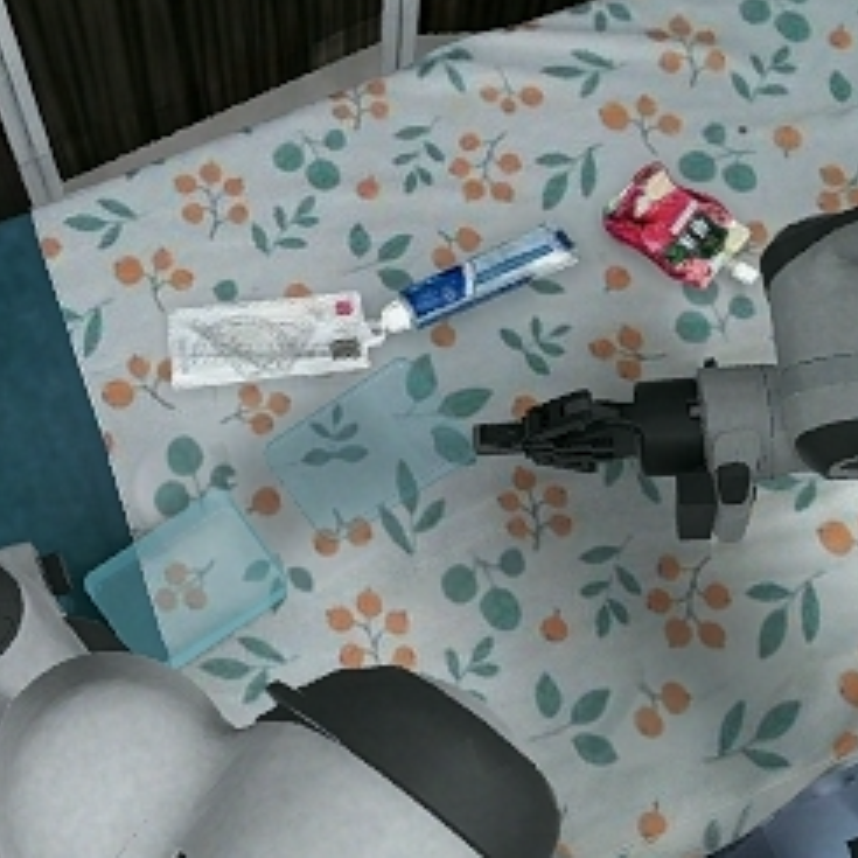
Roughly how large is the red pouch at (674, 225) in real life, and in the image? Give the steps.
Actual span ~ 12.3 cm
Edges: (623, 189), (734, 268)
Apparent span = sqrt((734 - 623)**2 + (268 - 189)**2) = 136 px
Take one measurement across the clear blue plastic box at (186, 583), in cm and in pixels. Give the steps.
Actual span ~ 10.7 cm
Edges: (152, 532), (222, 637)
Apparent span = sqrt((222 - 152)**2 + (637 - 532)**2) = 126 px
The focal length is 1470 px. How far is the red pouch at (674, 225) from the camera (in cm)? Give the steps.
Depth = focal length * actual span / apparent span = 1470 * 12.3 / 136 = 132.9 cm
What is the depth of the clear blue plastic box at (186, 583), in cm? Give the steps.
Depth = focal length * actual span / apparent span = 1470 * 10.7 / 126 = 124.8 cm
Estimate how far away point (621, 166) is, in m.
1.389
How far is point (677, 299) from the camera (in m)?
1.326
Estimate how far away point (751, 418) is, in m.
1.084
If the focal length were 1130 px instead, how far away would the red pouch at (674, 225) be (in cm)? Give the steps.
Depth = focal length * actual span / apparent span = 1130 * 12.3 / 136 = 102.2 cm
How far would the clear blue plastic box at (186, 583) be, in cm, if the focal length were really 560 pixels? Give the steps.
Depth = focal length * actual span / apparent span = 560 * 10.7 / 126 = 47.6 cm
